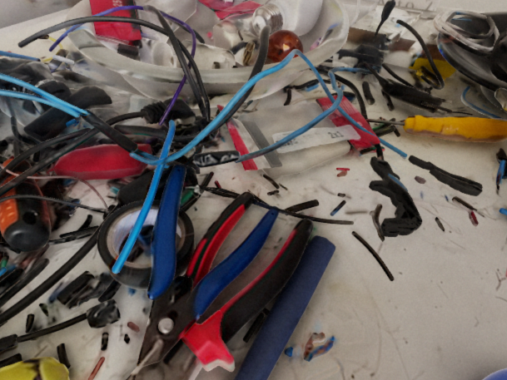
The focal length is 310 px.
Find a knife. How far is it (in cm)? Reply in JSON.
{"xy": [298, 300], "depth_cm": 16.7}
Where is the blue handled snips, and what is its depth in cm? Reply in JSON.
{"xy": [183, 308], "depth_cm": 15.1}
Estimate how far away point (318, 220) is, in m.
0.207
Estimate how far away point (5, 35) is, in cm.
43.1
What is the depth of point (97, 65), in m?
0.372
